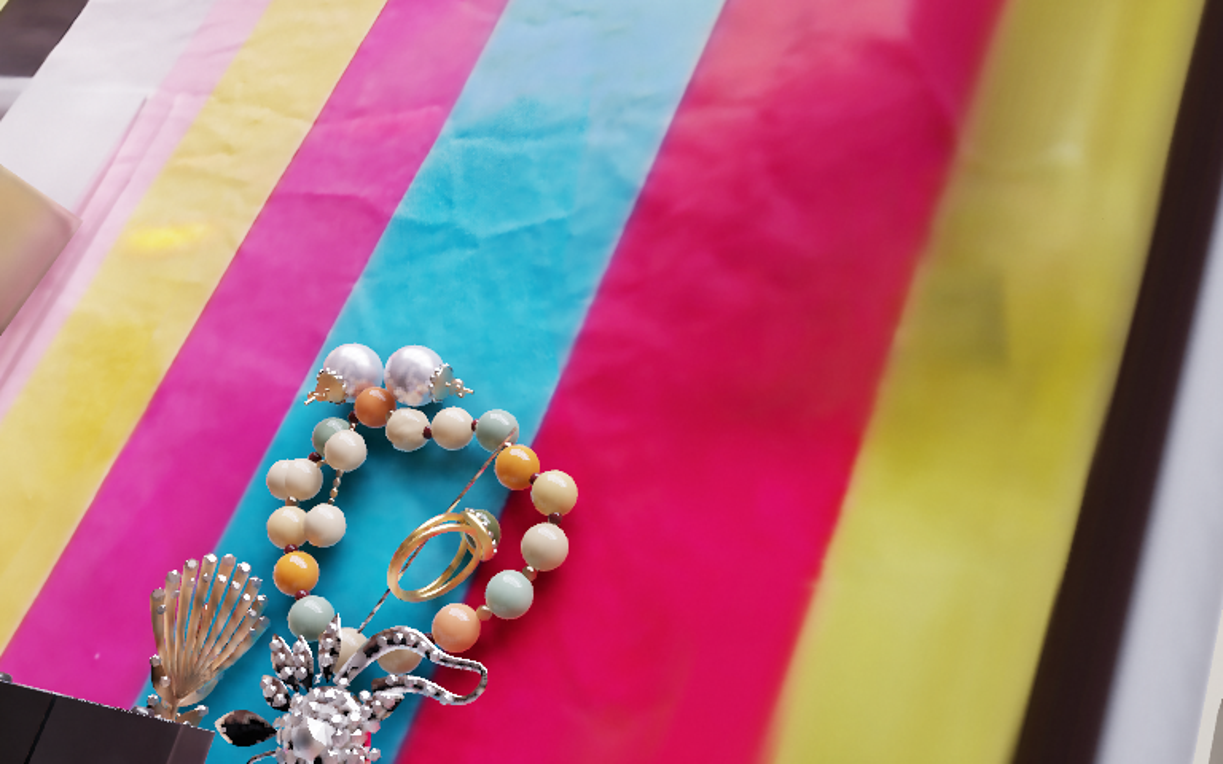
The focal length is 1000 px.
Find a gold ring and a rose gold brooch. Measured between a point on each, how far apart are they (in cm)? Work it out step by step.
Gold ring: pixel (472, 527), depth ≈ 20.4 cm
Rose gold brooch: pixel (179, 667), depth ≈ 21.1 cm
Gap across the image ≈ 7.0 cm
Depth gap = 21.1 − 20.4 = 0.7 cm
Distance = √(gap across the image² + depth gap²) = √(7.0² + 0.7²) = 7.0 cm
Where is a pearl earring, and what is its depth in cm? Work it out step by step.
Pixel: (341, 368)
Edge pixels: (343, 343), (343, 402)
Apparent size = 402 − 343 = 59 px
Real size ≈ 1.4 cm
Distance = focal length × real size ÷ apparent size = 1000 × 1.4 ÷ 59 = 23.7 cm
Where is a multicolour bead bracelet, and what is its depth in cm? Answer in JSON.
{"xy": [504, 588], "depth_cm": 19.8}
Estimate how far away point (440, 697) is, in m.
0.191
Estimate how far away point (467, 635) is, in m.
0.198
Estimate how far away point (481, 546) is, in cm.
20.8
